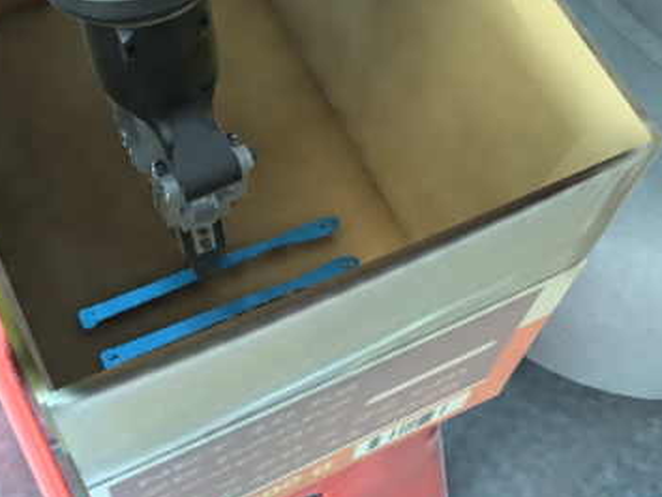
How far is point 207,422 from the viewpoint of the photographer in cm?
31.0

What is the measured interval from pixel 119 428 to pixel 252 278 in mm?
236

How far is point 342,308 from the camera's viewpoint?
0.285 metres

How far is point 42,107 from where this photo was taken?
1.795 feet

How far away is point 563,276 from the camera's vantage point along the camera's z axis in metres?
0.376

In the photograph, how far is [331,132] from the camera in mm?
559

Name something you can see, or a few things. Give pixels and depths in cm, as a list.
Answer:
- blue strip [124, 301]: 47.5 cm

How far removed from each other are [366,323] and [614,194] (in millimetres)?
91

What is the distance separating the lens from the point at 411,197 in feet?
1.664

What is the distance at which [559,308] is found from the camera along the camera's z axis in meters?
0.722

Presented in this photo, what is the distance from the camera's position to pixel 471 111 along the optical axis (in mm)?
416

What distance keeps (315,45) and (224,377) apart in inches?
12.34

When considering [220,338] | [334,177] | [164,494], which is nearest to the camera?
[220,338]

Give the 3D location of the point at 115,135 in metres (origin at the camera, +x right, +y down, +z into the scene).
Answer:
(-0.120, -0.063, 0.542)

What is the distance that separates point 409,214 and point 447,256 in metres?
0.225

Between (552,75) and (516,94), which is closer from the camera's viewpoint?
(552,75)

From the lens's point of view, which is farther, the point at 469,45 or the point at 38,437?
the point at 38,437

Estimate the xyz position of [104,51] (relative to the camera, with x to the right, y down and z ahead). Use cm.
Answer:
(-8.1, -7.0, 34.9)
